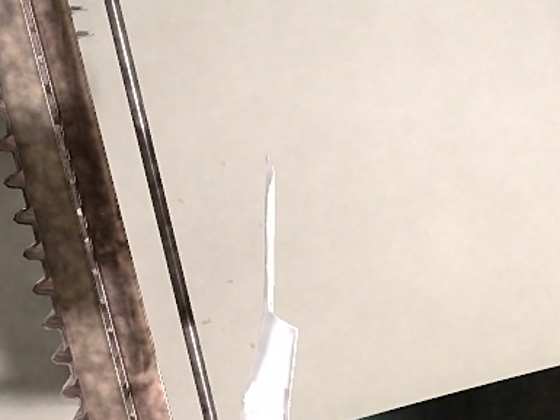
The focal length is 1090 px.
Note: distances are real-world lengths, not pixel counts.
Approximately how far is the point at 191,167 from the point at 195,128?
2.3 centimetres

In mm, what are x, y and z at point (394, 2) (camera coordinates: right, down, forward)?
(65, -118, 613)

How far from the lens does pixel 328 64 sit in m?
0.620

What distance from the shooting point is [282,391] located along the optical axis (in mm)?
180

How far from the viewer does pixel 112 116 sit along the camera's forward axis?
2.064 ft

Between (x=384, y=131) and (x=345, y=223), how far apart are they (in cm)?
5.8

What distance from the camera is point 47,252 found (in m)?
0.412

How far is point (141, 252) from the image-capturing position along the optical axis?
0.644 m

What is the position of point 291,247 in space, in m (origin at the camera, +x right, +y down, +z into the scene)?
(0.007, 0.022, 0.641)

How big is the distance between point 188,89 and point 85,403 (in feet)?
0.817

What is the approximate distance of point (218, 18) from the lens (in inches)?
24.30

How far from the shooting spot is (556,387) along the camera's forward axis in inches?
58.83

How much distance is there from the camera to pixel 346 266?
0.642m
